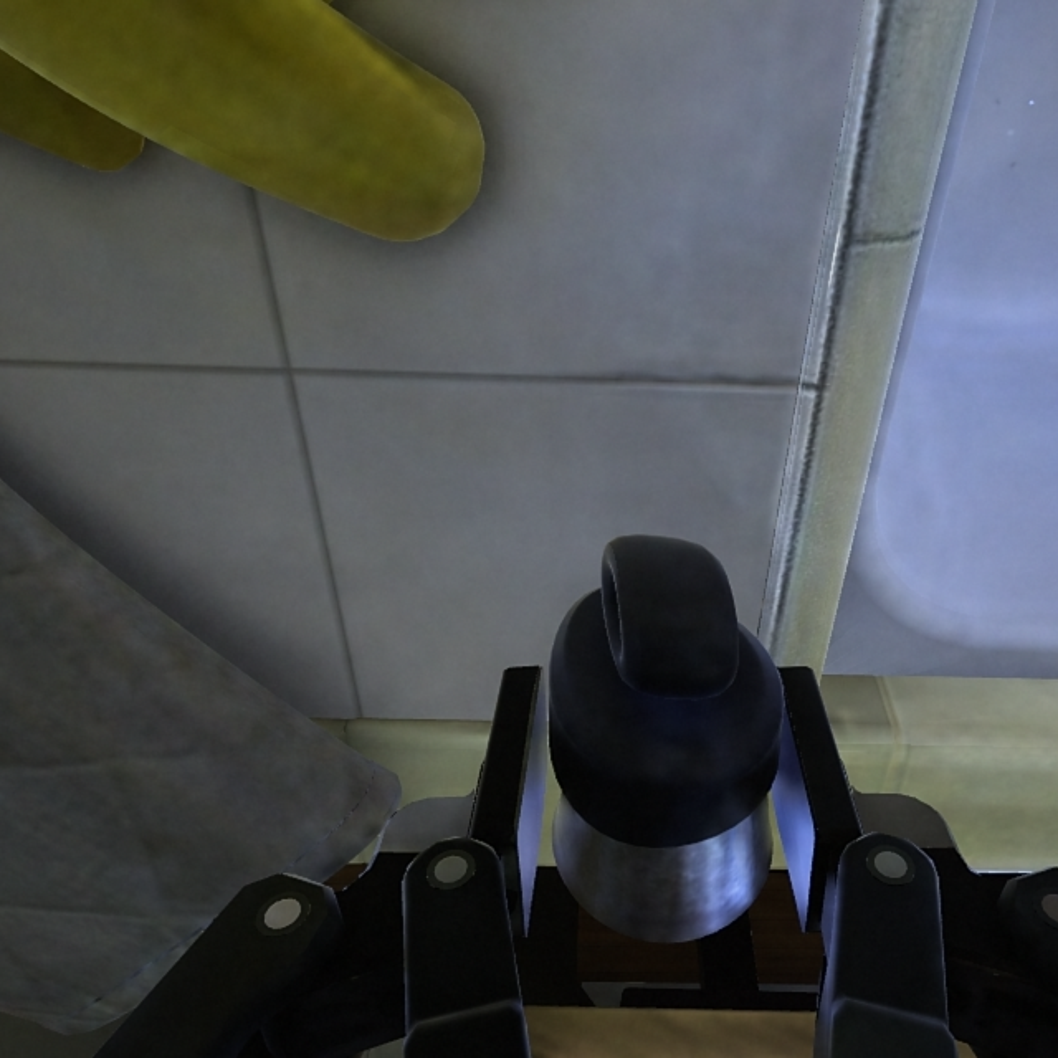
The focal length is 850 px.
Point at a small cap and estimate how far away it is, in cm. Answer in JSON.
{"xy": [706, 741], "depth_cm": 12.1}
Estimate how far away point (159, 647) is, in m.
0.196
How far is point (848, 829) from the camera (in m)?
0.112
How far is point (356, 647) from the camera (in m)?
0.227
